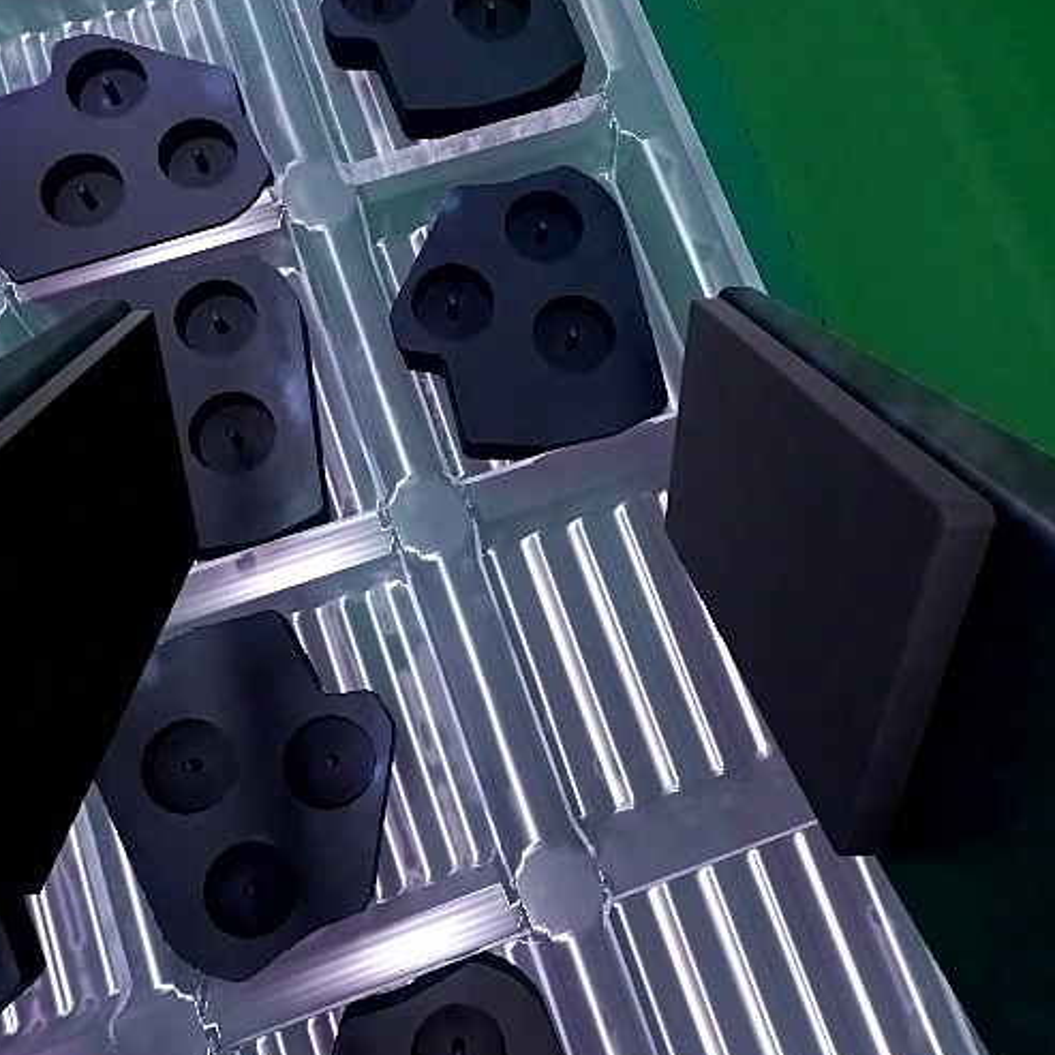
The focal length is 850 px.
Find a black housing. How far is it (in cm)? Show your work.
Location: (474, 300)
Endpoints: (396, 347), (639, 284)
Size in the image = sqrt((639 - 396)^2 + (347 - 284)^2) = 251 px
Real size ≈ 4.1 cm
Depth = focal length * real size / size in the image = 850 * 4.1 / 251 = 13.9 cm
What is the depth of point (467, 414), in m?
0.132
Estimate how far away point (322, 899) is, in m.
0.118
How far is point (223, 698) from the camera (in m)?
0.123
